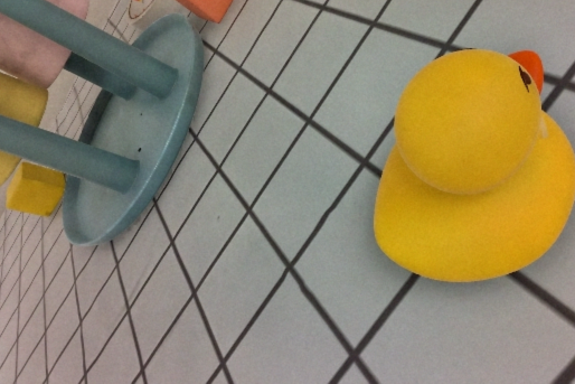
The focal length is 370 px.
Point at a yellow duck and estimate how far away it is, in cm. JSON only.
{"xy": [512, 162], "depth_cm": 6.8}
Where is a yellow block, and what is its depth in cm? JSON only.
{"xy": [37, 188], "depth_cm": 33.3}
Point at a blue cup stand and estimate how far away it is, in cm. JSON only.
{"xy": [148, 100], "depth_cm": 27.7}
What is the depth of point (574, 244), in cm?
8.4
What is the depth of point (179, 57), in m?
0.264
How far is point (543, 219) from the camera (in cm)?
7.5
